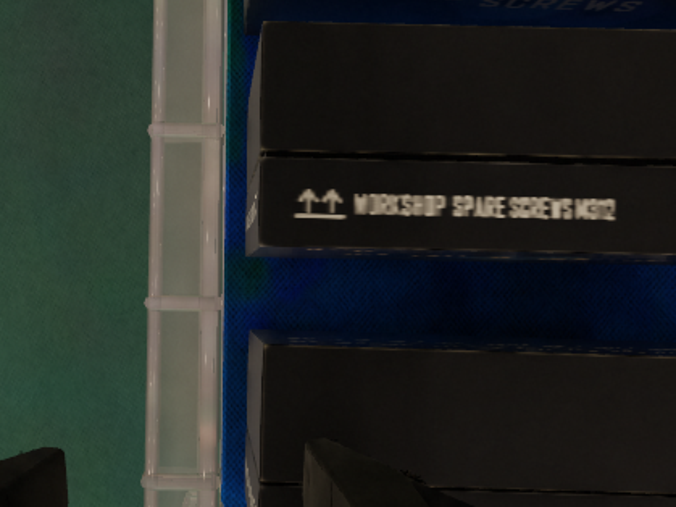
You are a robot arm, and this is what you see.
### would 10cm of forward travel leave the gripper short of the black box near (389, 79)
A: Yes
B: No
B

### would 10cm of forward travel leave the gripper short of the point at (502, 134)
A: No
B: Yes
A

### would 13cm of forward travel leave the gripper short of the point at (638, 141)
A: No
B: Yes
A

### would 30cm of forward travel leave the gripper short of the point at (268, 5)
A: Yes
B: No
B

### In the photo, does the black box near (389, 79) appear to the left of the hand?
A: No
B: Yes
A

### Before approaching the point at (268, 5), how far must I move horizontally and vertically to be lined up?
A: right: 2.2cm; down: 5.6cm
B: left: 2.2cm; down: 5.6cm
C: left: 2.2cm; up: 5.6cm
D: right: 2.2cm; up: 5.6cm
D

### So if I just push forward from here, do I pass within 5cm of the point at (638, 141)?
A: Yes
B: No
B

### Is the point at (502, 134) on the left or right of the gripper as seen in the photo?
A: right
B: left
A

